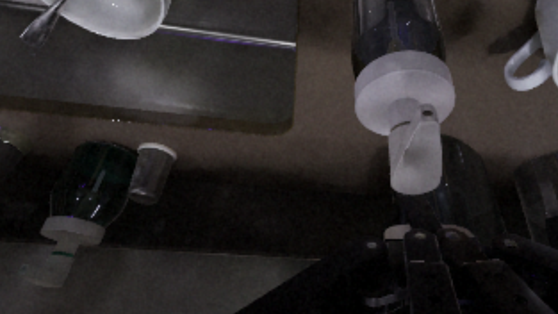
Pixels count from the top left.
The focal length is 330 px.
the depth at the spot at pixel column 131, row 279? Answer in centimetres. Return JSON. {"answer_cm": 49}
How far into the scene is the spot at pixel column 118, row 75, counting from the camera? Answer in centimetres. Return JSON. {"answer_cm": 49}
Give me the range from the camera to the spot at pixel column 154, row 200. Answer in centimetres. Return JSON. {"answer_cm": 45}
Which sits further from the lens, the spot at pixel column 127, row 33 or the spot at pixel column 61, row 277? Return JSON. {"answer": "spot at pixel column 127, row 33"}
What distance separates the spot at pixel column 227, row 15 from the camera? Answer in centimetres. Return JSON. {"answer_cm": 50}
